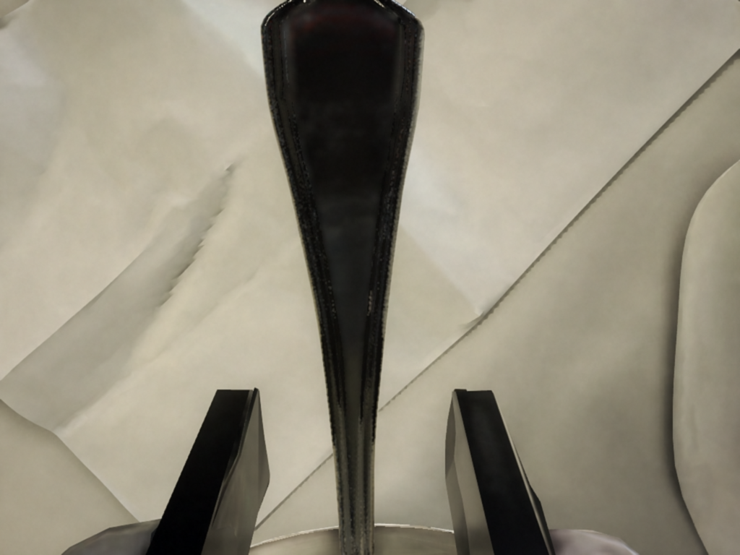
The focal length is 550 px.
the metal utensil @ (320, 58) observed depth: 66 millimeters
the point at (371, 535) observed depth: 101 millimeters
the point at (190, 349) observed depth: 155 millimeters
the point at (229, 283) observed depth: 154 millimeters
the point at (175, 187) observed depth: 152 millimeters
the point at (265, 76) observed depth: 67 millimeters
